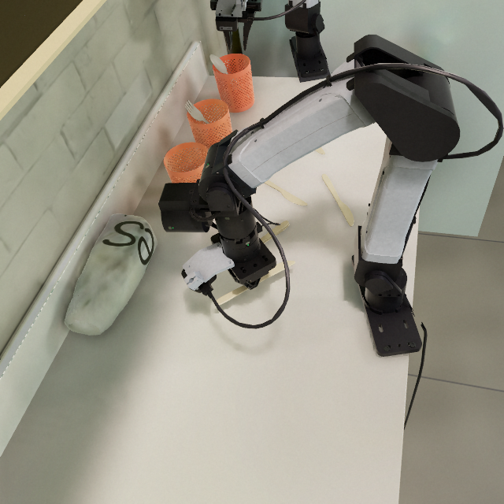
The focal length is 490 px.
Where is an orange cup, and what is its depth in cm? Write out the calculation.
Location: (242, 104)
Opposite edges: (230, 54), (237, 112)
Size in pixels = sqrt((237 - 230)^2 + (112 - 54)^2) = 58 px
True size: about 13.9 cm
Depth = focal length * true size / size in pixels = 490 * 13.9 / 58 = 117.4 cm
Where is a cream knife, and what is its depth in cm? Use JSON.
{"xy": [344, 209], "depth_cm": 97.6}
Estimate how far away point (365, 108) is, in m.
0.51
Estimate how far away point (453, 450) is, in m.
1.42
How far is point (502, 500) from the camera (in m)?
1.32
